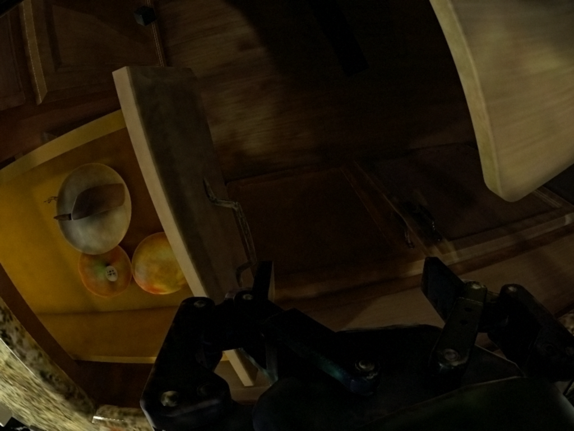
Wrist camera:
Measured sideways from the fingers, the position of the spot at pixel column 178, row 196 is 10.8 cm to the left.
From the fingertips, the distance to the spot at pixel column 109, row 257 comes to 24.7 cm.
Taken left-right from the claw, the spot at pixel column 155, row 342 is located 19.6 cm to the left.
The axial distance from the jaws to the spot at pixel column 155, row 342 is 9.1 cm.
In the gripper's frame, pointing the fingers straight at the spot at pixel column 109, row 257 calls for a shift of 22.7 cm to the left and 4.0 cm down.
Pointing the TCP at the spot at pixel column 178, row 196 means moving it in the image up.
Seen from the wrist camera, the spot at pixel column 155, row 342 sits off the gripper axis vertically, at 15.2 cm down.
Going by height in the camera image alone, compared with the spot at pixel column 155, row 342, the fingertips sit higher.
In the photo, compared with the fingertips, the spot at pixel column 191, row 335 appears lower.
